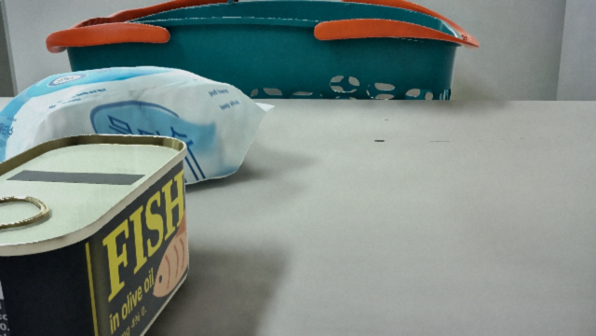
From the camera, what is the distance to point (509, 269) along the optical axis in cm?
25.3

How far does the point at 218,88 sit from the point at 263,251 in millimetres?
106

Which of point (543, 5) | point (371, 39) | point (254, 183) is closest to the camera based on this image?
point (254, 183)

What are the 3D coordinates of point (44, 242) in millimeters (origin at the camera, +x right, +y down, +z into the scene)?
(-60, 17, 158)

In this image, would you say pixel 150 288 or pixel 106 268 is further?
pixel 150 288

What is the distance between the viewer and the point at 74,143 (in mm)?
251

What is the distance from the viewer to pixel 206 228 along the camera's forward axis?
29.6 centimetres

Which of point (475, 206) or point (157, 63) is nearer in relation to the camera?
point (475, 206)

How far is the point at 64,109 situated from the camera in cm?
29.7

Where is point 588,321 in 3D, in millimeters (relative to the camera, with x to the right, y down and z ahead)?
(93, 49, 217)

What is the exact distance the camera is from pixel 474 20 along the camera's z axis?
819 millimetres

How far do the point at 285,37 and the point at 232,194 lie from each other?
0.787 ft

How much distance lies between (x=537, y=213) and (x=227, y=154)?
0.505ft

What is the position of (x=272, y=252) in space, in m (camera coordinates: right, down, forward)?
(-0.010, 0.034, 0.271)

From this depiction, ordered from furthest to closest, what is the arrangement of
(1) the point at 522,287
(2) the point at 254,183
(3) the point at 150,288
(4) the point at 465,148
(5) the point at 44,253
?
(4) the point at 465,148 > (2) the point at 254,183 > (1) the point at 522,287 > (3) the point at 150,288 > (5) the point at 44,253

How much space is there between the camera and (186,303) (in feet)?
0.762

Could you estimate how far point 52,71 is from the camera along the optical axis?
89.8 centimetres

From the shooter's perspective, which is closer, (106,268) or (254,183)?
(106,268)

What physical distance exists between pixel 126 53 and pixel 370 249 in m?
0.367

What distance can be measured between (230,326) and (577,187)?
20.8 cm

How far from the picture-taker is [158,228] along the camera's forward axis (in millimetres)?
215

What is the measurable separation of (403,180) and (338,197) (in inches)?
1.69

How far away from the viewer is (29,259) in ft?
0.523
